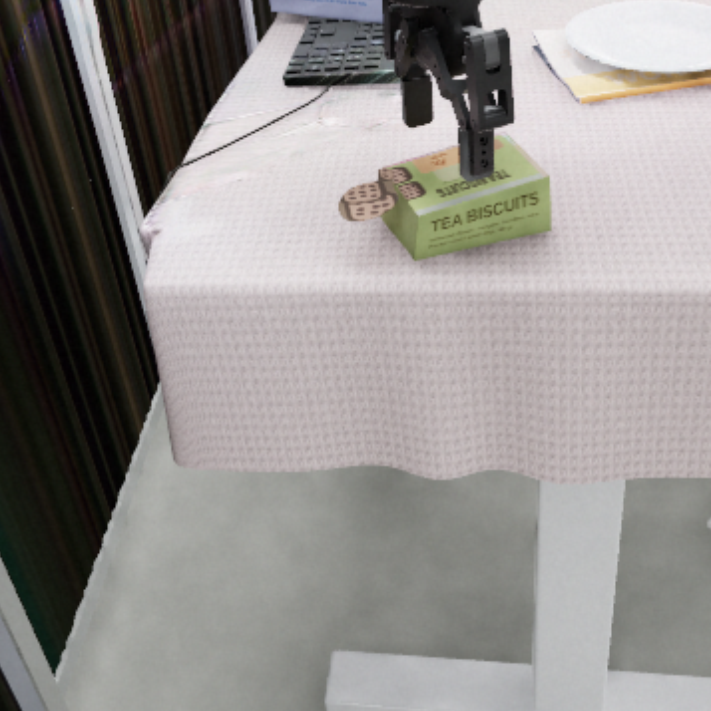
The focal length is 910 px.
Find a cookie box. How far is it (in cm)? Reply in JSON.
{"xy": [429, 192], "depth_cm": 63.1}
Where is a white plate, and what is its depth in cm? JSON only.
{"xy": [640, 34], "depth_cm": 91.8}
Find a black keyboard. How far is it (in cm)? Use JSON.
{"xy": [321, 44], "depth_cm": 97.5}
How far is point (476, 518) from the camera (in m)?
1.352
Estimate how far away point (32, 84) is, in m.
1.079
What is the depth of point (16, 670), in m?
0.962
